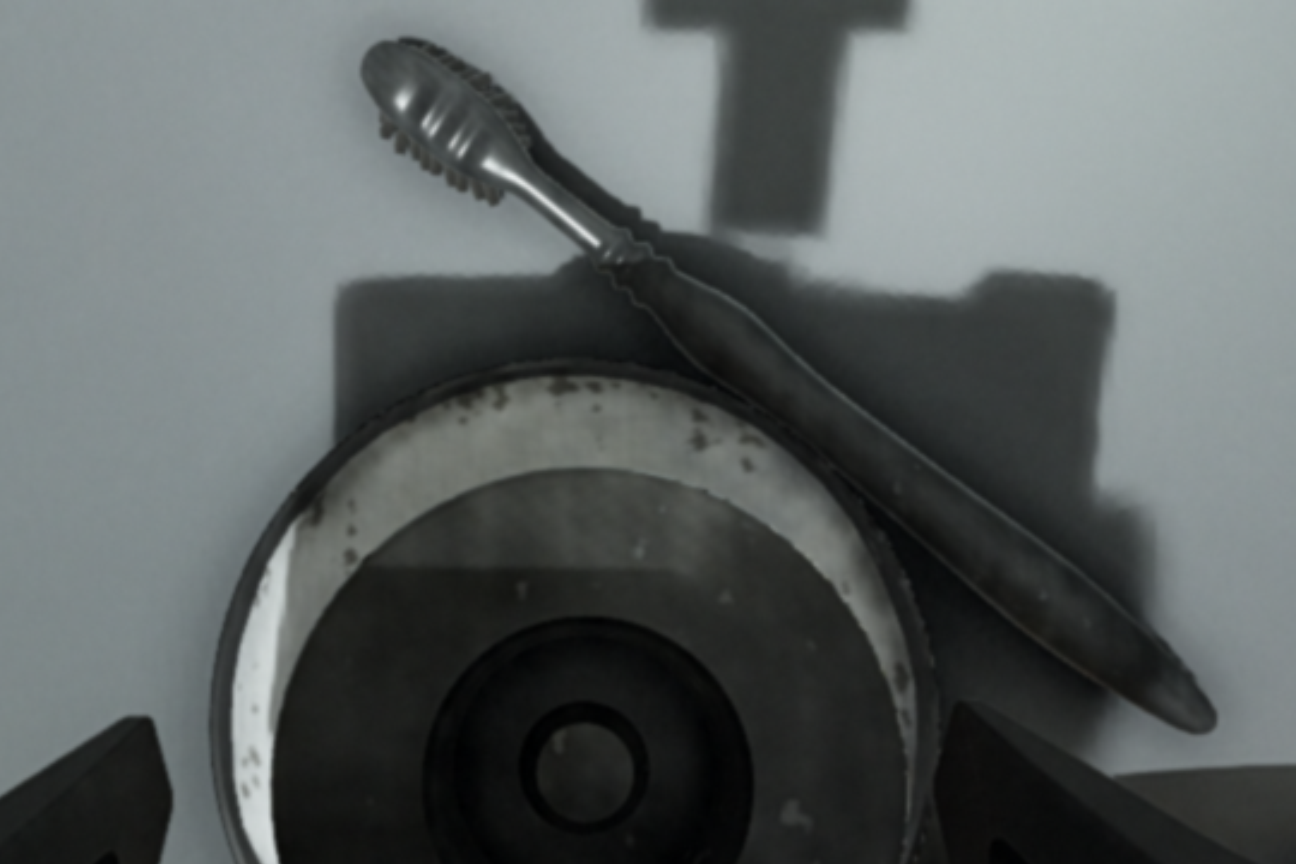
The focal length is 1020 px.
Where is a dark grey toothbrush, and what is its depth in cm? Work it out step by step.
Location: (1023, 577)
Endpoints: (364, 53), (1204, 693)
Size in pixels = √((1204 - 364)² + (693 - 53)²) = 1056 px
Real size ≈ 18.3 cm
Distance from the camera = focal length · real size / size in pixels = 1020 · 18.3 / 1056 = 17.7 cm
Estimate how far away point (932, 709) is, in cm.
18.0
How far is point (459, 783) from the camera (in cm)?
10.9
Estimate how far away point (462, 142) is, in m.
0.18
